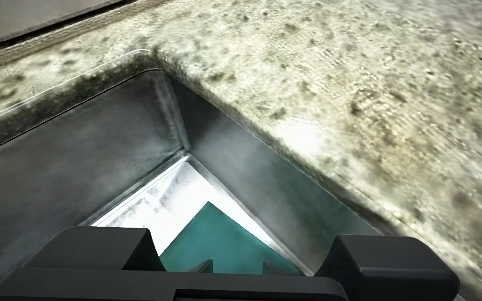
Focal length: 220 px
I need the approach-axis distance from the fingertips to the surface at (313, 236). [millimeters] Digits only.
28
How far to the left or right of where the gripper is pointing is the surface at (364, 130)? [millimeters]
73 to the right
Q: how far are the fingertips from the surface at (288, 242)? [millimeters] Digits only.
85
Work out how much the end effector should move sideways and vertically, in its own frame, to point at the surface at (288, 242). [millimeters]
48 to the right and 39 down
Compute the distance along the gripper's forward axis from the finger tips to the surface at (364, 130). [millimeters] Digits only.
14
